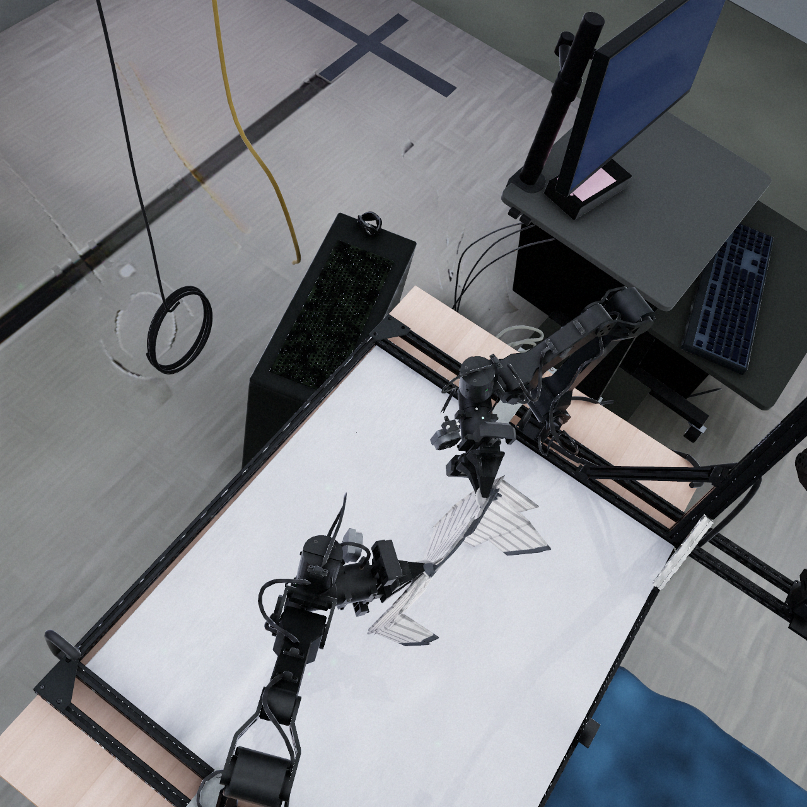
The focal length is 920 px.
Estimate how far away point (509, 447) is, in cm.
186.3
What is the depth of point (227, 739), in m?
1.468
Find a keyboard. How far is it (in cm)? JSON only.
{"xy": [739, 262], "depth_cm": 214.4}
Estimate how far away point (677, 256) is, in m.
2.043
